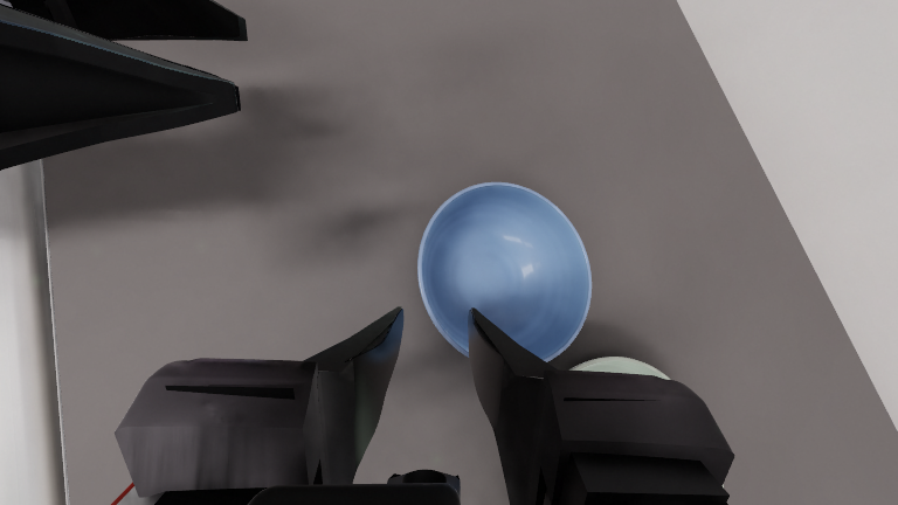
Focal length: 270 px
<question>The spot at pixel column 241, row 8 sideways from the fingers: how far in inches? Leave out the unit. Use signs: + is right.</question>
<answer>-7.1</answer>
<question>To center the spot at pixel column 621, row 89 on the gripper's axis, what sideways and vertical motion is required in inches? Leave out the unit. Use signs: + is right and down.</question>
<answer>9.3, -6.5</answer>
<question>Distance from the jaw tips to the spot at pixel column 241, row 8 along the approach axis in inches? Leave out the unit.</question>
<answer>7.6</answer>
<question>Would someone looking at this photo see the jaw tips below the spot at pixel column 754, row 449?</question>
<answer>no</answer>
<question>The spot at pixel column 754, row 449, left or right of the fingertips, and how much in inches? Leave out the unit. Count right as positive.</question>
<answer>12.8</answer>
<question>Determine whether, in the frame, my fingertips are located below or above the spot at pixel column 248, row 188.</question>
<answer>below</answer>
